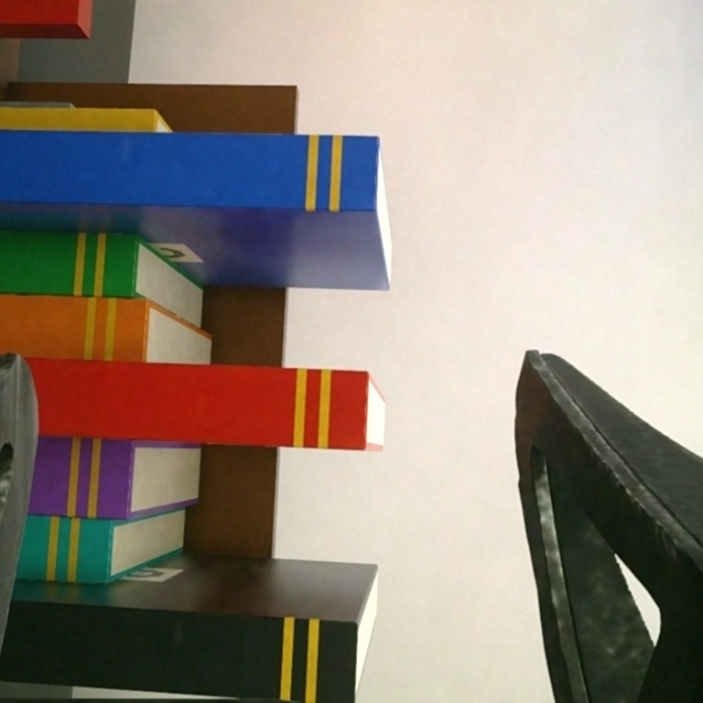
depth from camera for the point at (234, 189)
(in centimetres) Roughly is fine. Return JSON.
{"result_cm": 31}

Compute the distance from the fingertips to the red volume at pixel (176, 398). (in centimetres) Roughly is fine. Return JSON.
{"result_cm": 17}

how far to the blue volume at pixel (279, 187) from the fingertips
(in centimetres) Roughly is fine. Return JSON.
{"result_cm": 18}

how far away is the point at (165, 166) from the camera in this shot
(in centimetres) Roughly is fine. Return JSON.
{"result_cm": 32}

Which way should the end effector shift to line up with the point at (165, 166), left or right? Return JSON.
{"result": "left"}

